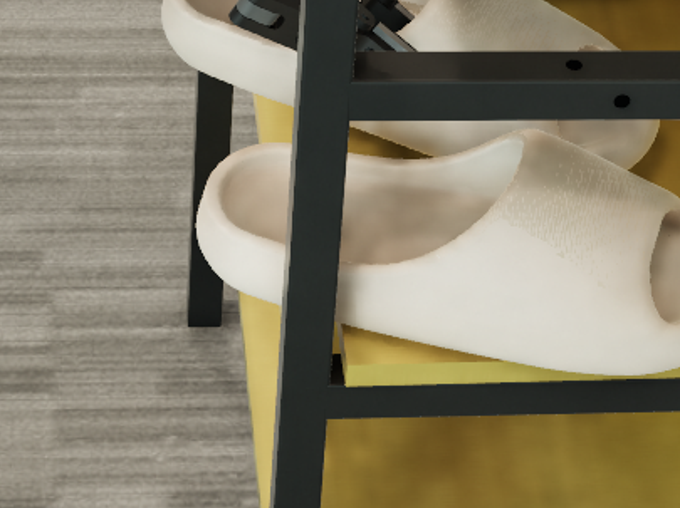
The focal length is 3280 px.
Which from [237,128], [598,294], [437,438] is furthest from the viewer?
[237,128]

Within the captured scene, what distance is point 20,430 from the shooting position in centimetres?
224.9

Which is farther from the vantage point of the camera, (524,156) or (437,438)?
(437,438)

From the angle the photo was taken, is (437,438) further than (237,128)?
No

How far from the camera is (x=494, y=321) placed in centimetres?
160.3

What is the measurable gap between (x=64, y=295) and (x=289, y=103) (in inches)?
25.32

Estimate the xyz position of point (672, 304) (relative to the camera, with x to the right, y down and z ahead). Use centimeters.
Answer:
(16.5, 2.5, 162.4)

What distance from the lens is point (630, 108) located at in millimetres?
1525

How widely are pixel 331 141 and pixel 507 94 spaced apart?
3.34 inches

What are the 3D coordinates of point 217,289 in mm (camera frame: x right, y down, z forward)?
(-86, 25, 2314)

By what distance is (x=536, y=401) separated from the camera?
164.1 cm

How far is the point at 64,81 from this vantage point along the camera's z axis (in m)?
2.54

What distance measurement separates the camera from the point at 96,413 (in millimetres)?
2265

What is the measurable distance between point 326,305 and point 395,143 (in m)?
0.18

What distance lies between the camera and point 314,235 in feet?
5.11

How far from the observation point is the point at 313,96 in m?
1.50

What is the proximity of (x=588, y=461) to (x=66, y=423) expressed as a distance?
53.5 centimetres

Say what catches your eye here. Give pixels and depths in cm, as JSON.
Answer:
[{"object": "beige slipper", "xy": [422, 257], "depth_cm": 160.4}]
